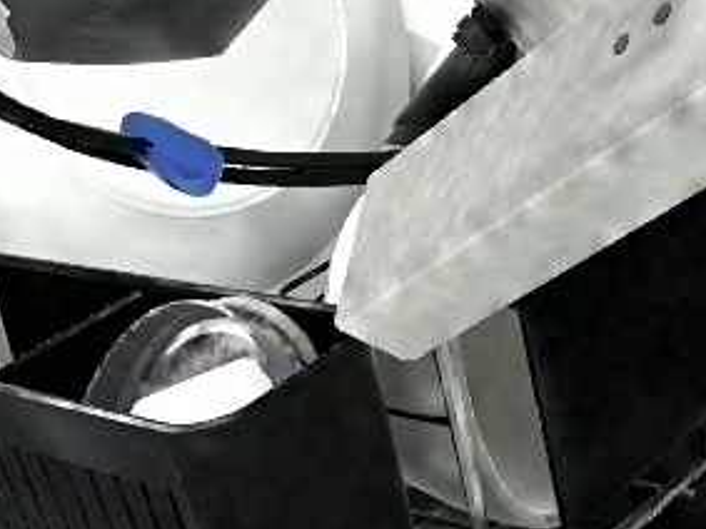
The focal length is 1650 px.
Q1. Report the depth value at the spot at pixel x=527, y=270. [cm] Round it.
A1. 31 centimetres

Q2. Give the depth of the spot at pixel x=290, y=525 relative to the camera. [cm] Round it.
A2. 38 centimetres

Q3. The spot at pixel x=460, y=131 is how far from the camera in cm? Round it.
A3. 33 centimetres

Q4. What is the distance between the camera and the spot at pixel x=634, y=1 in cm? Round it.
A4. 29 centimetres

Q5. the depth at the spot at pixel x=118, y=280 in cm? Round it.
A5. 46 centimetres

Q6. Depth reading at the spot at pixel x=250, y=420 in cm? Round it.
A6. 36 centimetres

